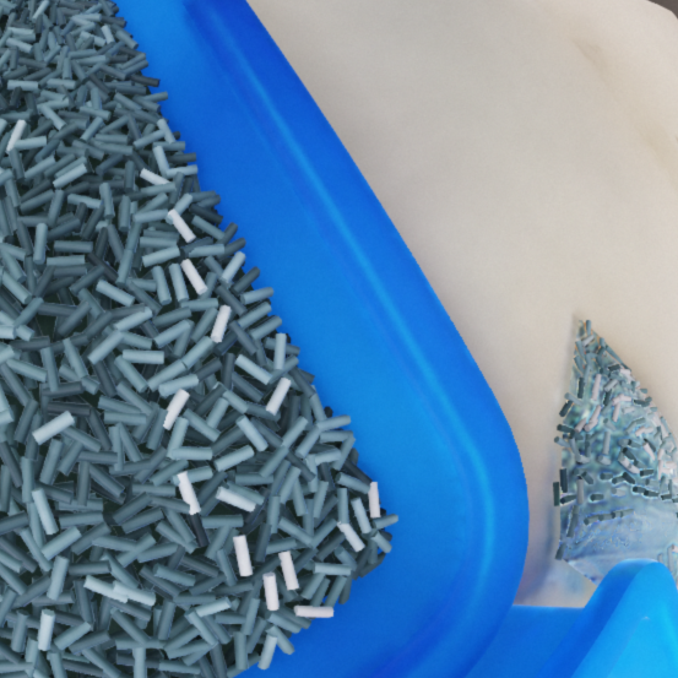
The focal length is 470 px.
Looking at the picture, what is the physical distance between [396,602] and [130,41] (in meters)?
0.17

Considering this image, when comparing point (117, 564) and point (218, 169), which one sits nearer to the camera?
point (117, 564)

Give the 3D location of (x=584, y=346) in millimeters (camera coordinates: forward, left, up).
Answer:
(171, -97, -5)

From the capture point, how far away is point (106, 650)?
74 millimetres

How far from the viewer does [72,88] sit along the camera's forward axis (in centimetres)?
9.9

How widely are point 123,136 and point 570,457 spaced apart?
0.17m

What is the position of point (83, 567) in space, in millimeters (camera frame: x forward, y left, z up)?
(74, 48, -44)

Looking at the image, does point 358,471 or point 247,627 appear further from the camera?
point 358,471

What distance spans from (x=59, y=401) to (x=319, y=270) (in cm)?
6.2

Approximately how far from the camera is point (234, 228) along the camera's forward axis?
112 millimetres

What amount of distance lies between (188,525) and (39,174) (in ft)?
0.28

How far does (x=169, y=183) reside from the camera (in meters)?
0.10

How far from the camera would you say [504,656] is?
0.10m

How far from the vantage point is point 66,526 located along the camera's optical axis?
2.93 inches

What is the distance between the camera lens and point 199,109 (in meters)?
0.11

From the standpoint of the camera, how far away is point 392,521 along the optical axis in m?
0.11

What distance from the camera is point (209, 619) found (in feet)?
0.27

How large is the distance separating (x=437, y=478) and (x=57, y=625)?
87 millimetres

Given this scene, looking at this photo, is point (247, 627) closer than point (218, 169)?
Yes

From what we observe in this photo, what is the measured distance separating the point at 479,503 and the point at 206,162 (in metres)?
0.11

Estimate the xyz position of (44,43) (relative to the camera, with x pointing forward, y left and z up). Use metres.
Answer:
(0.097, 0.085, 0.081)
